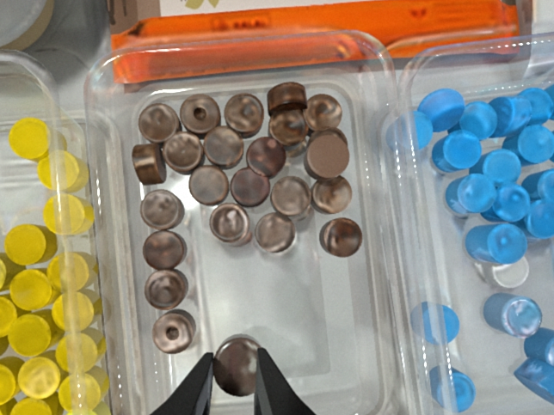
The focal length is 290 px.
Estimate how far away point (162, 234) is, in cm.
13.1
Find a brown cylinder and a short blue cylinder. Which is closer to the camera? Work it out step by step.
Brown cylinder: pixel (232, 367), depth: about 10.0 cm
Short blue cylinder: pixel (439, 112), depth: about 13.3 cm
Compare the depths: 10.0 < 13.3
Answer: brown cylinder
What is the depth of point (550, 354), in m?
0.133
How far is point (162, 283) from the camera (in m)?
0.132
